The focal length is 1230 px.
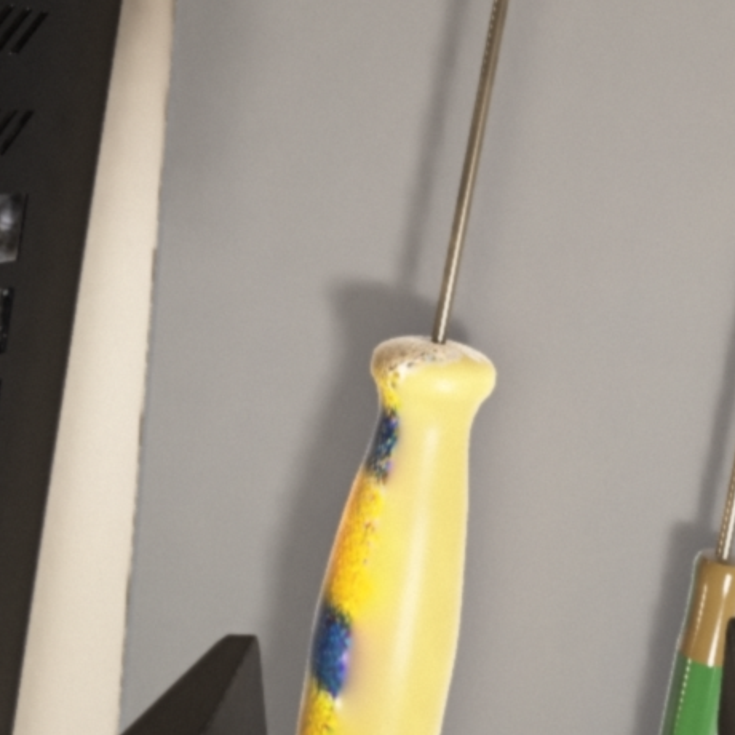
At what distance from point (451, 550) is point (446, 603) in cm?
1.1

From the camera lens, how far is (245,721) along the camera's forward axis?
0.351ft

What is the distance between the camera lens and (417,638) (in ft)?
0.846

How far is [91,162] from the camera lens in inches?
11.34

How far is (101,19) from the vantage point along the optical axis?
27.6 centimetres

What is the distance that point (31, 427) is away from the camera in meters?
0.293

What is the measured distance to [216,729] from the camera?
9.6 centimetres

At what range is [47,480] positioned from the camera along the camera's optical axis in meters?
0.307

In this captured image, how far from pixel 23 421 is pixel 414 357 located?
9.6cm

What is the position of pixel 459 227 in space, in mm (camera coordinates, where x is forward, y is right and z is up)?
(252, 19, 29)

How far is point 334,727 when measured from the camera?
265 millimetres

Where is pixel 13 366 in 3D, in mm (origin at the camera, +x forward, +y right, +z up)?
(279, -77, 1)
